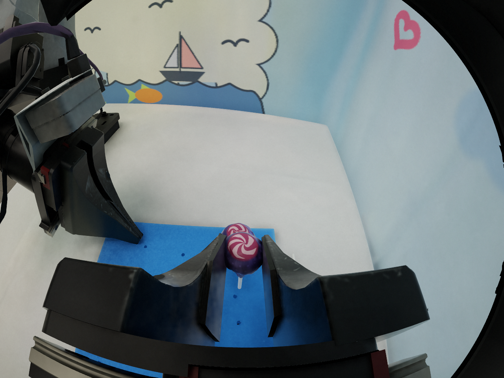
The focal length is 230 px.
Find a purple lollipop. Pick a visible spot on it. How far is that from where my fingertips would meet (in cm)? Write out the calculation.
Where the fingertips would meet: pixel (242, 233), depth ≈ 14.2 cm
Purple lollipop: pixel (247, 248), depth ≈ 12.8 cm
Ahead = object depth − fingertip depth = 12.8 − 14.2 = -1.4 cm
Right of the fingertips ≈ 0.3 cm
Down from the fingertips ≈ 0.6 cm
Straight-line distance = √(ahead² + right² + down²) = √((-1.4)² + 0.3² + 0.6²) = 1.6 cm
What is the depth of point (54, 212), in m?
0.162
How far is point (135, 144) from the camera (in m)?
0.367
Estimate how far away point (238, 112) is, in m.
0.494
